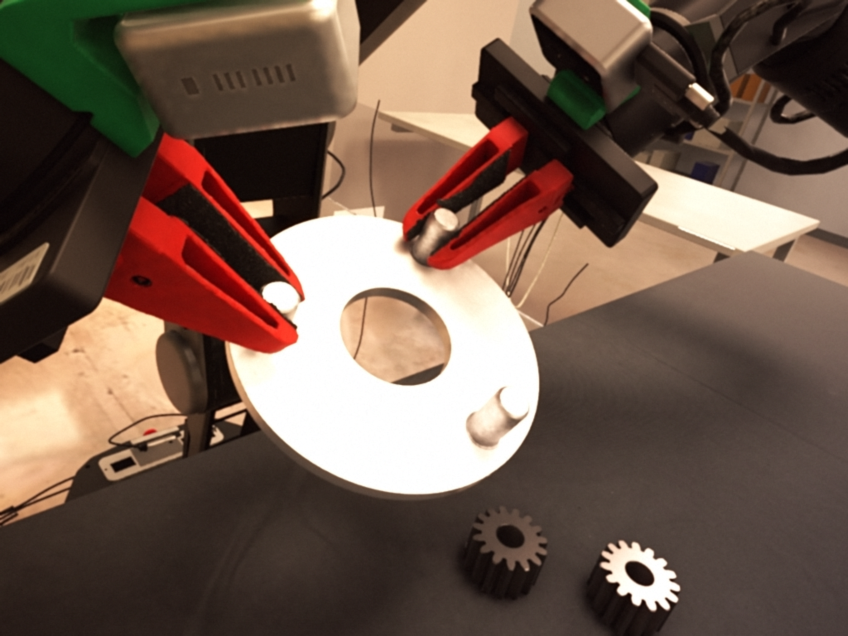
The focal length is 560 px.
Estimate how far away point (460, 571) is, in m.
0.307
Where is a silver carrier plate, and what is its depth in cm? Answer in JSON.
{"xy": [308, 382], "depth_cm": 20.9}
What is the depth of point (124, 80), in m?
0.117
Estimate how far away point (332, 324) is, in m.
0.229
